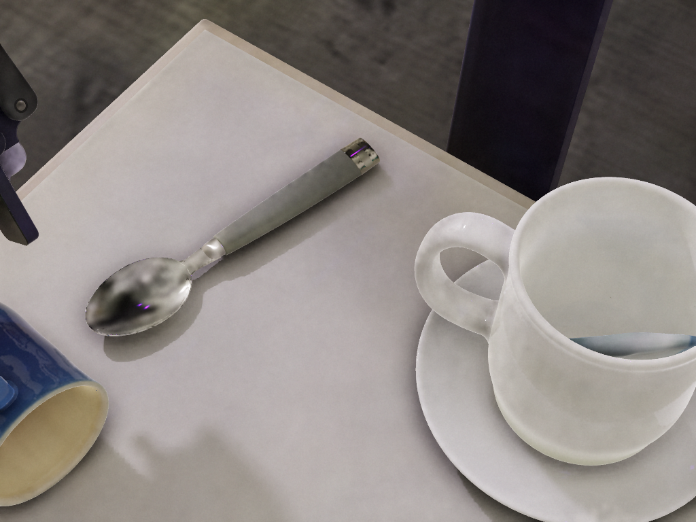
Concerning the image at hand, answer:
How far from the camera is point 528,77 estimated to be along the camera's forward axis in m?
0.940

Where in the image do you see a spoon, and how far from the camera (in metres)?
(131, 299), 0.626 metres

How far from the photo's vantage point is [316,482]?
58.2 centimetres

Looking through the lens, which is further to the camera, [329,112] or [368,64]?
[368,64]

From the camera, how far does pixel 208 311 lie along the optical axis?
62.8 centimetres

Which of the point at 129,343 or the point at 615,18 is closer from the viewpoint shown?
the point at 129,343

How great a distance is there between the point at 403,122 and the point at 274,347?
68.6 centimetres

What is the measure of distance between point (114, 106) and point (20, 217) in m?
0.156

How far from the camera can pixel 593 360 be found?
0.505 m

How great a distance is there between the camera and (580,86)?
0.939m

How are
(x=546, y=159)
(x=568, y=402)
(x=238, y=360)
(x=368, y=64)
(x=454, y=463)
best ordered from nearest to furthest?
(x=568, y=402) < (x=454, y=463) < (x=238, y=360) < (x=546, y=159) < (x=368, y=64)

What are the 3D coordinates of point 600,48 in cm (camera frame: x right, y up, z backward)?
(24.5, 20.6, -134.7)

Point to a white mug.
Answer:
(607, 414)

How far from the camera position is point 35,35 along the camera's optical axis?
131.6 centimetres

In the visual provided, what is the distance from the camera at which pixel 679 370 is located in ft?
1.685

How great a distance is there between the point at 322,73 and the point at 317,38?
4.6 centimetres

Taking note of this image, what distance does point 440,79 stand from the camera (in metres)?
1.313

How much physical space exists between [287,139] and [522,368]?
0.203 meters

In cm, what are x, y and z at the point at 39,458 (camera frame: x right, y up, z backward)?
(-12.8, -8.2, -57.5)
